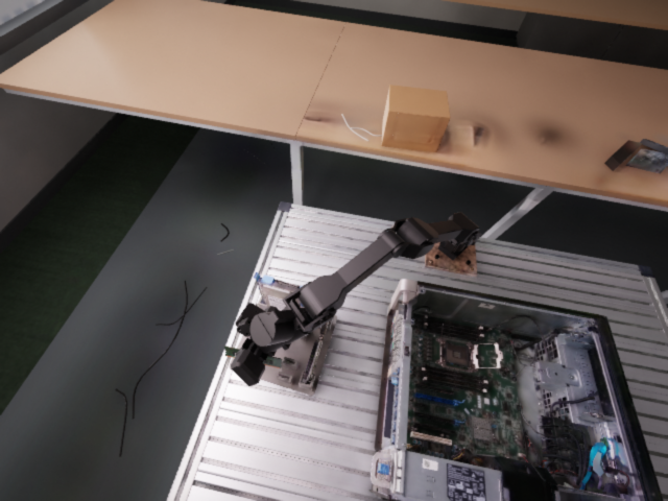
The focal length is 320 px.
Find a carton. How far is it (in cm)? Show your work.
Position in the image: (409, 117)
Opposite edges: (384, 115), (448, 122)
Size in the image = sqrt((448 - 384)^2 + (122 - 115)^2) = 64 px
True size ≈ 25.7 cm
Depth = focal length * true size / size in the image = 320 * 25.7 / 64 = 128.5 cm
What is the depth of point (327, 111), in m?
1.509
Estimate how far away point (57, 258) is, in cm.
185.7
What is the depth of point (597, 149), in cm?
144.7
